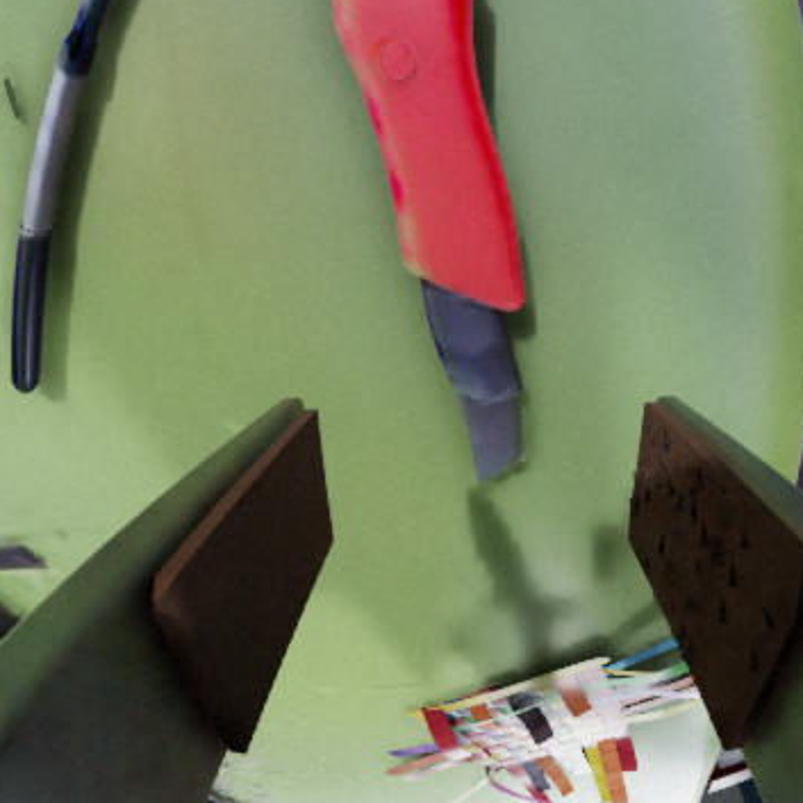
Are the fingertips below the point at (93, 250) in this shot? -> yes
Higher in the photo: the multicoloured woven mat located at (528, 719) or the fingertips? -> the fingertips
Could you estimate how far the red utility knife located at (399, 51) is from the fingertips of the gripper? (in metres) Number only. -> 0.094
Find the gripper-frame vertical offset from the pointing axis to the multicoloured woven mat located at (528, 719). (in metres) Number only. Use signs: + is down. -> 0.248
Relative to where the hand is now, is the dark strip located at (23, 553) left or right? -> left
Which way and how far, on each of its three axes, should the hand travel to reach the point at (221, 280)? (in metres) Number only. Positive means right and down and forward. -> -0.076, -0.031, 0.069
